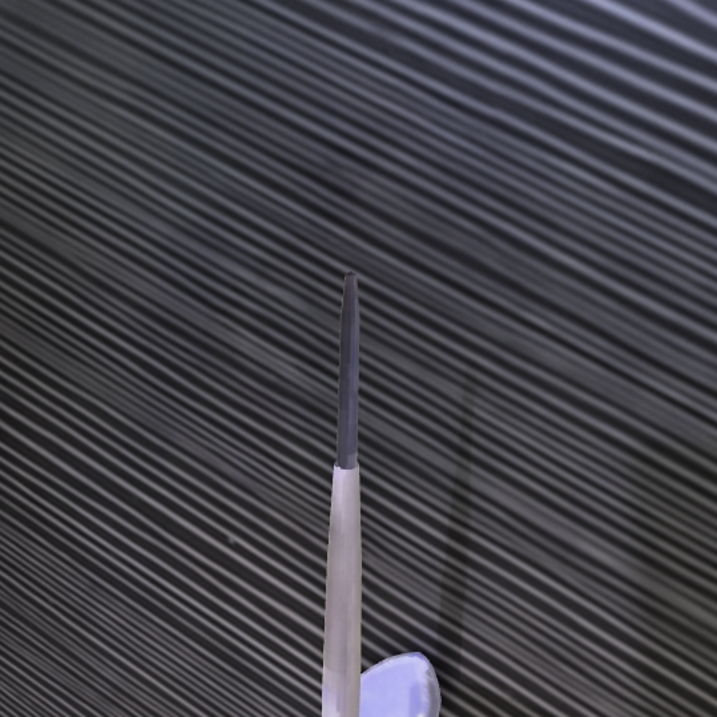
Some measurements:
Give the depth of pixel (x=677, y=366) relative to the camera.
0.12 meters
What's the distance to pixel (x=221, y=504) from the camera position?
0.15 meters
depth from camera for pixel (x=113, y=588)
0.16 meters
Now find how far pixel (x=144, y=214) is from pixel (x=154, y=99).
0.02 meters
From the camera, how far is pixel (x=144, y=214)?
0.14 meters
distance camera pixel (x=117, y=51)
0.14 meters
Would you say pixel (x=154, y=99) sits under 0.08 meters away from the camera? Reply YES or NO.
NO
